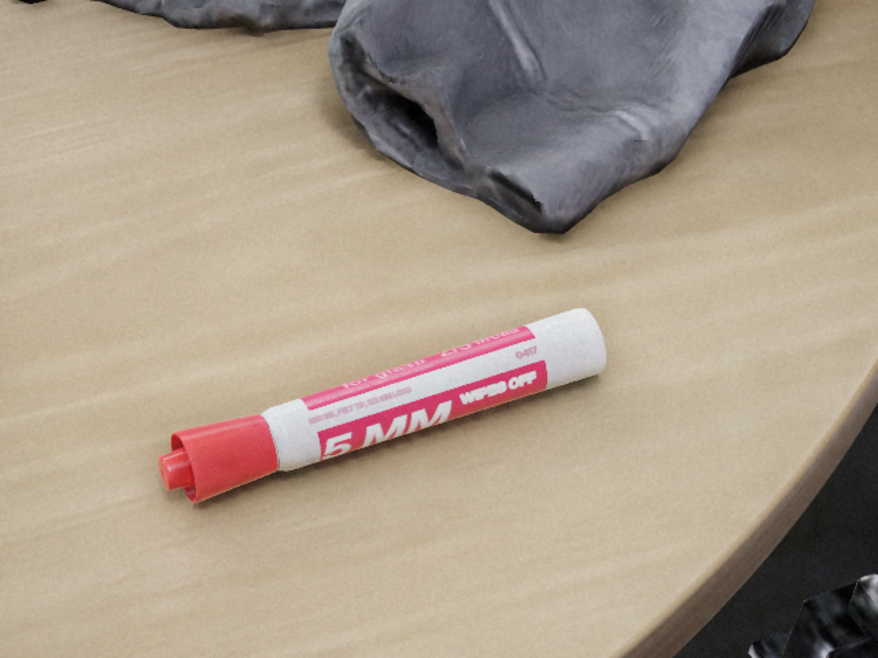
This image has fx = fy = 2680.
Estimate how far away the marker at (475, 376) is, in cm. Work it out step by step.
Physical size ~ 9.2 cm
Edges: (274, 442), (601, 336)
Size in pixels = sqrt((601 - 274)**2 + (442 - 336)**2) = 344 px
Depth = focal length * physical size / size in pixels = 2680 * 9.2 / 344 = 71.7 cm
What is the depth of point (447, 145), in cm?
75.2
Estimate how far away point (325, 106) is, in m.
0.78
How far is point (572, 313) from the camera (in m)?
0.71
